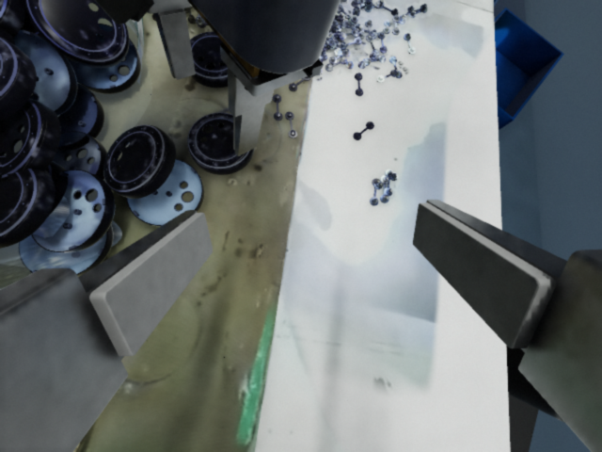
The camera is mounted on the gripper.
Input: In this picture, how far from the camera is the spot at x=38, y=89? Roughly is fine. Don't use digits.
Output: twenty centimetres
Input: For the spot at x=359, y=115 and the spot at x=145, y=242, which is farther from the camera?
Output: the spot at x=359, y=115
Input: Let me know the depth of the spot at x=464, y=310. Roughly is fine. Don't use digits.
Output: twenty-four centimetres
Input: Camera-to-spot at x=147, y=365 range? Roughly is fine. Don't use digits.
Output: nineteen centimetres
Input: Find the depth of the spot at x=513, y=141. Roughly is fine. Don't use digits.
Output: one hundred twenty-six centimetres
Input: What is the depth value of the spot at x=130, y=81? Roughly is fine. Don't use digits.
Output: twenty-two centimetres
